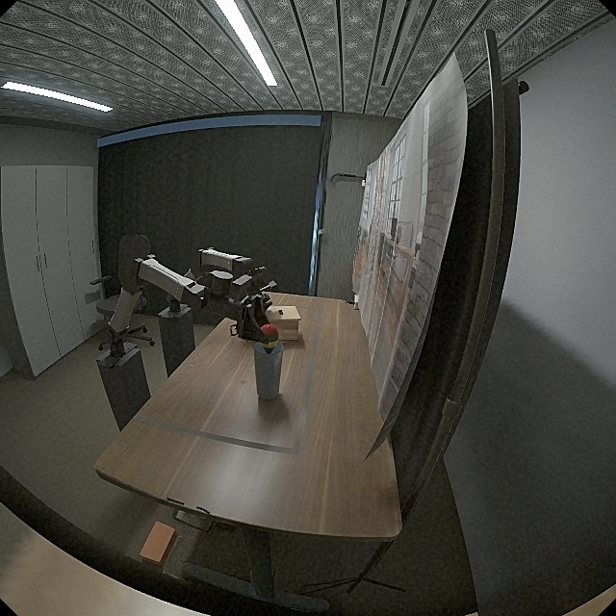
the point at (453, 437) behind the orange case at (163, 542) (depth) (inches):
25.5
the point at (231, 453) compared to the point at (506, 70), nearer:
point at (231, 453)
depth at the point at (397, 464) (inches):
27.4
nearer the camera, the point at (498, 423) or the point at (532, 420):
point at (532, 420)
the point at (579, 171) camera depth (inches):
27.1
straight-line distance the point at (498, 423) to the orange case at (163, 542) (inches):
66.9
